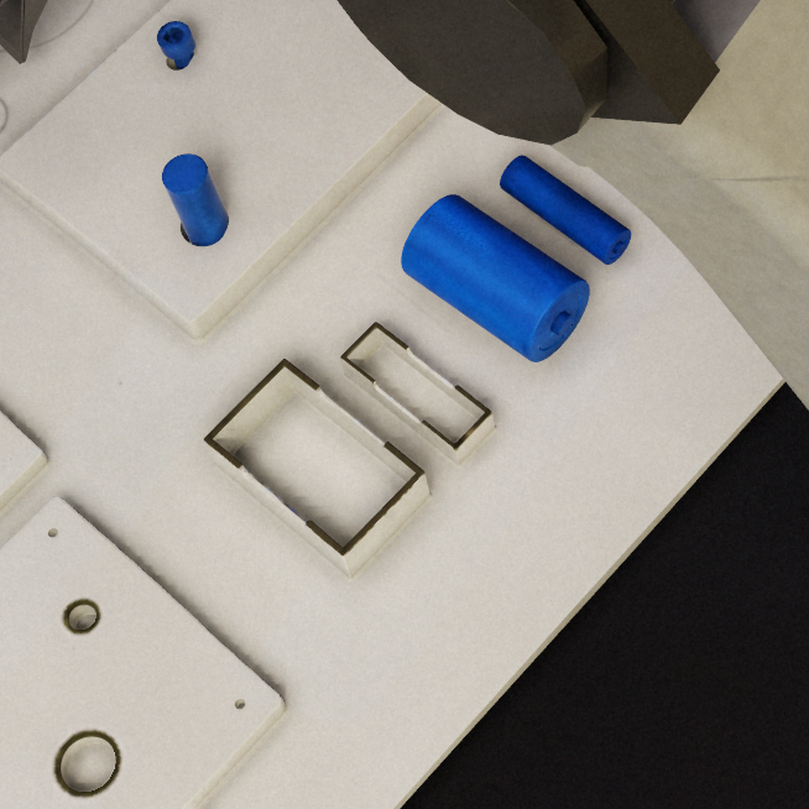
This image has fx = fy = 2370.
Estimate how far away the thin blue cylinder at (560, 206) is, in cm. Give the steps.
Real size ≈ 5.2 cm
Edge pixels: (505, 167), (624, 252)
Size in pixels = √((624 - 505)² + (252 - 167)²) = 146 px
Depth = focal length · real size / size in pixels = 2370 · 5.2 / 146 = 84.4 cm
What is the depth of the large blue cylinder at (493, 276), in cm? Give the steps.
Real size ≈ 6.5 cm
Edge pixels: (415, 223), (573, 331)
Size in pixels = √((573 - 415)² + (331 - 223)²) = 191 px
Depth = focal length · real size / size in pixels = 2370 · 6.5 / 191 = 80.7 cm
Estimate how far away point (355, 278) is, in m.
0.83
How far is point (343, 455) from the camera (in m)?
0.80
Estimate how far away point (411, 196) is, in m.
0.85
